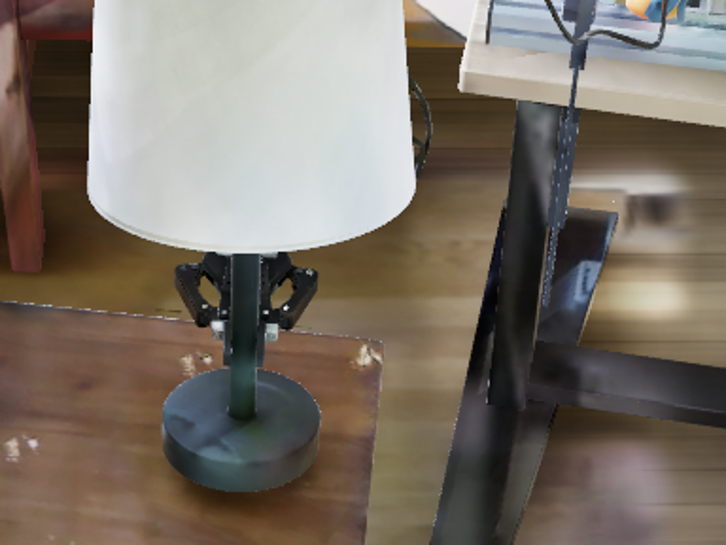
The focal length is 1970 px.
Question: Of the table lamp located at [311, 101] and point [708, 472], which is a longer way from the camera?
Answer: Point [708, 472].

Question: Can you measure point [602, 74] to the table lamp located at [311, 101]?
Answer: Approx. 0.37 m.

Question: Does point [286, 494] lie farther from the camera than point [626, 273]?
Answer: No.

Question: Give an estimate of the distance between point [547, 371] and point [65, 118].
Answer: Approx. 0.92 m.

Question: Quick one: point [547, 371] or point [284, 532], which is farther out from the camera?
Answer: Point [547, 371].

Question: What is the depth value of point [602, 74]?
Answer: Approx. 1.82 m.

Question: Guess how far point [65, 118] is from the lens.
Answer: Approx. 2.98 m.

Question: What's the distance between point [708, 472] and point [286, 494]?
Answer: Approx. 0.87 m.

